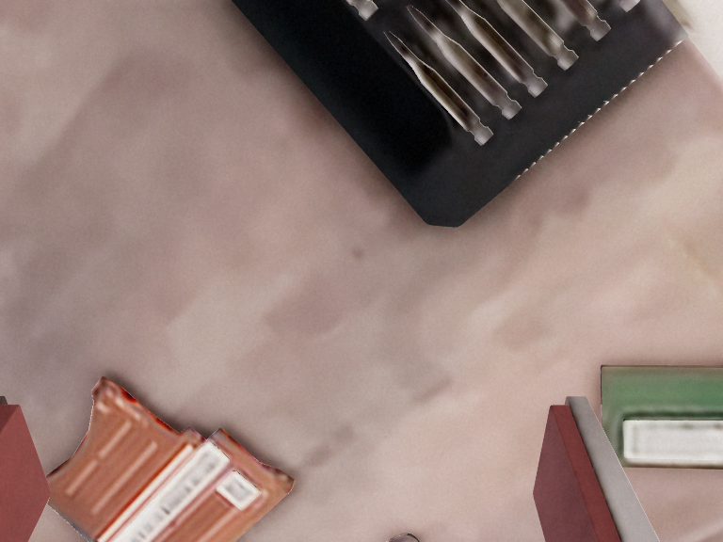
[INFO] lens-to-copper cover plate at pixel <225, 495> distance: 20.2cm
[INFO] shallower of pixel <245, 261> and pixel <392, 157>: Pixel <392, 157>
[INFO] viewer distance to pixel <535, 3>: 13.1cm
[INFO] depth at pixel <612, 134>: 15.0cm
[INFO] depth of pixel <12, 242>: 18.9cm
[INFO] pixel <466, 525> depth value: 19.4cm
